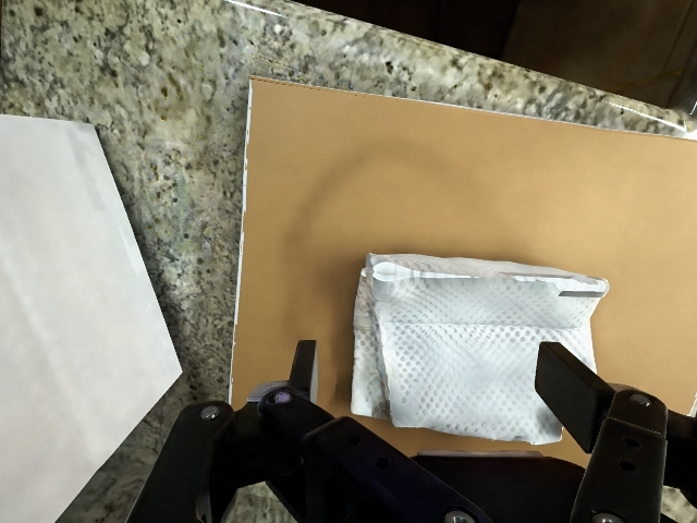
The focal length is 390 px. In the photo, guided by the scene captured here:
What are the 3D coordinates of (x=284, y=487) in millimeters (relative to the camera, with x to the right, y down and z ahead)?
(-17, 61, 107)

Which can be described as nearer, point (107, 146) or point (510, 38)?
point (107, 146)

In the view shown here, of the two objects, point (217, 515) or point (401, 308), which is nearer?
point (217, 515)

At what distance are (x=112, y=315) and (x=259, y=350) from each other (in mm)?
118

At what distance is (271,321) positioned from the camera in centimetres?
33.9

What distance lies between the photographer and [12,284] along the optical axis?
0.220 meters

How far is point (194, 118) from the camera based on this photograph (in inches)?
13.08

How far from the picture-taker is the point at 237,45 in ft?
1.040

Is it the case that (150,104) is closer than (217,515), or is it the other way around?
(217,515)

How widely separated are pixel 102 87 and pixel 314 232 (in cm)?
21.6

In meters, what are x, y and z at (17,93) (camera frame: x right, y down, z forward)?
(-0.279, -0.142, 0.331)

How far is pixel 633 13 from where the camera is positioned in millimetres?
486

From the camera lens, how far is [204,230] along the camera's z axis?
1.172 ft

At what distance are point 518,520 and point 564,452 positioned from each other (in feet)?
1.169

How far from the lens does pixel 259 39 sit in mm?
315

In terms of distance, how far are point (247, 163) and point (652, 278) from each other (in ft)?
1.100

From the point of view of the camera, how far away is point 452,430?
31.7 centimetres
